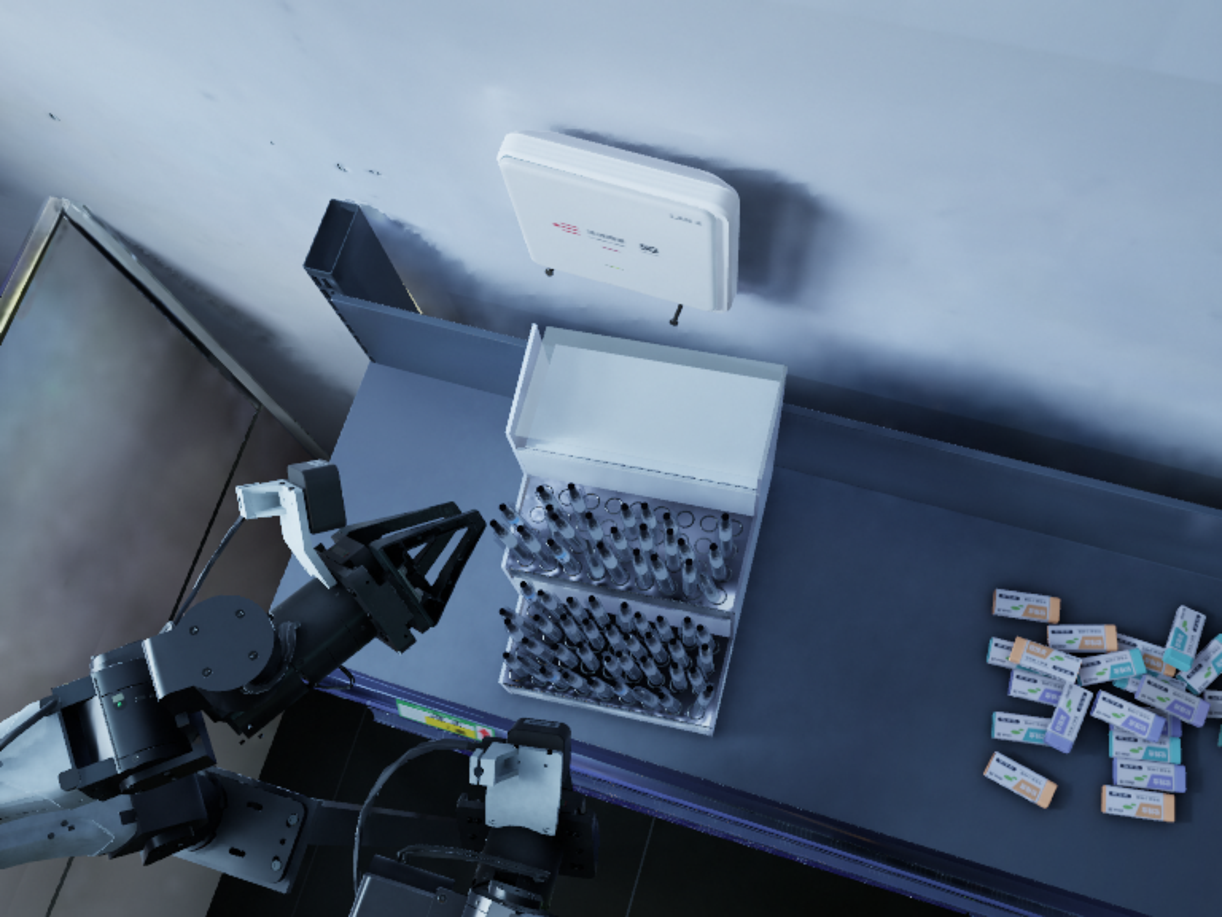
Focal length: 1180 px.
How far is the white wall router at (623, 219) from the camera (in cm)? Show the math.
True size ≈ 17.0 cm
Edge pixels: (507, 189), (738, 249)
Size in the image = √((738 − 507)² + (249 − 189)²) = 239 px
Depth = focal length × true size / size in the image = 1180 × 17.0 / 239 = 83.9 cm
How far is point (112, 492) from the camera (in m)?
1.498
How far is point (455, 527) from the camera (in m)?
0.797
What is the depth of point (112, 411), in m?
1.448
